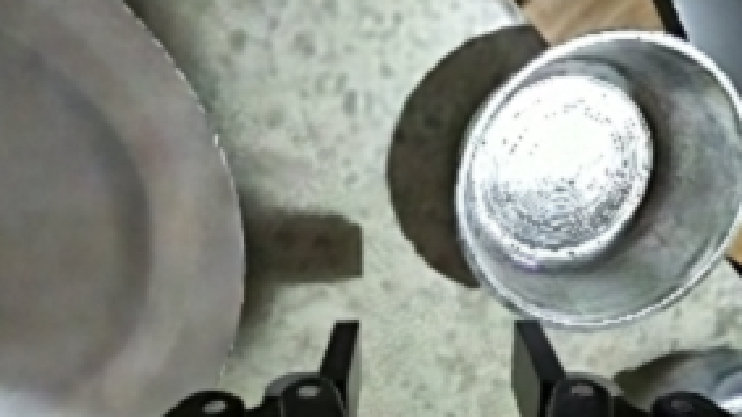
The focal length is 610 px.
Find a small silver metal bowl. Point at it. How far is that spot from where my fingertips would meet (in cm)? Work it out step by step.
Where the fingertips would meet: pixel (435, 348), depth ≈ 17.7 cm
Small silver metal bowl: pixel (572, 205), depth ≈ 26.3 cm
Forward = object depth − fingertip depth = 26.3 − 17.7 = 8.6 cm
Right of the fingertips ≈ 6.3 cm
Down from the fingertips ≈ -4.3 cm
Distance = √(forward² + right² + down²) = √(8.6² + 6.3² + (-4.3)²) = 11.5 cm
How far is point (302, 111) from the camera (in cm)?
23.7
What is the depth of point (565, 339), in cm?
28.5
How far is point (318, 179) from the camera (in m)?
0.25
